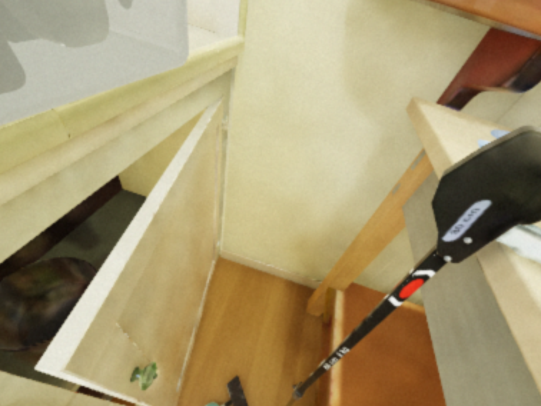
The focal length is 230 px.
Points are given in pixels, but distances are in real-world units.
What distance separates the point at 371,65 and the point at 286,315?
0.931m

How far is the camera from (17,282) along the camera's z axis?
59.0 cm

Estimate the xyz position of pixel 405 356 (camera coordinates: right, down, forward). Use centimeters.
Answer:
(44.2, 49.7, 68.3)

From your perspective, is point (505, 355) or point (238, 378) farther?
point (238, 378)

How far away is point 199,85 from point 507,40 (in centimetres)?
49.6

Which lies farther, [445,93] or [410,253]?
[410,253]

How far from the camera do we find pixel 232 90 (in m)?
0.599

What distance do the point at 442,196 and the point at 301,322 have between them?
944 mm

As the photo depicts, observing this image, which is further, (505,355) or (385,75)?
(385,75)

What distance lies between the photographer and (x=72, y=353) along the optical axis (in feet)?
0.569

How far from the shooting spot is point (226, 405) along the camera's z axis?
70.0 centimetres

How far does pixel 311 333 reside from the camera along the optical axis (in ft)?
3.047

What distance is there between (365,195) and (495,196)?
0.551 metres

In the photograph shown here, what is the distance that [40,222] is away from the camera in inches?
9.11

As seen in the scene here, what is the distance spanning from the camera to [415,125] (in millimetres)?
402

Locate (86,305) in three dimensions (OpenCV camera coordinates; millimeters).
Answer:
(-155, 89, 197)

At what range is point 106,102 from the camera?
23.3 cm

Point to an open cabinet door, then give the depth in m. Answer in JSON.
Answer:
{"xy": [166, 256], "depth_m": 0.370}
